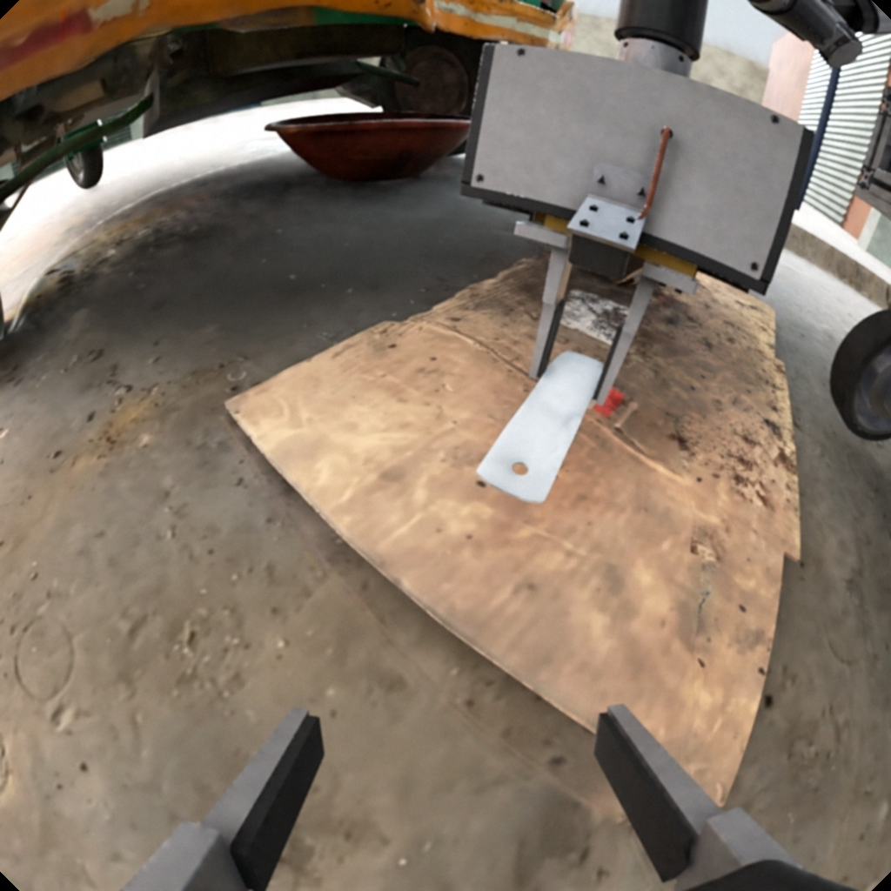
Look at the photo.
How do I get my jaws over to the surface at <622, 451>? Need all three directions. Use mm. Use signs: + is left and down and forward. [-120, -75, 195]
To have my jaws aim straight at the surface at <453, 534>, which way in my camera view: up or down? up
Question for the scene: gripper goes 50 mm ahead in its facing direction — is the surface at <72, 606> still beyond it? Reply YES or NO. YES
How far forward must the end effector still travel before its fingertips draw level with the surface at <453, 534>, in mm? 137
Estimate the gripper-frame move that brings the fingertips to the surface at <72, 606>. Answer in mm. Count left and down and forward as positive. [240, 29, 104]
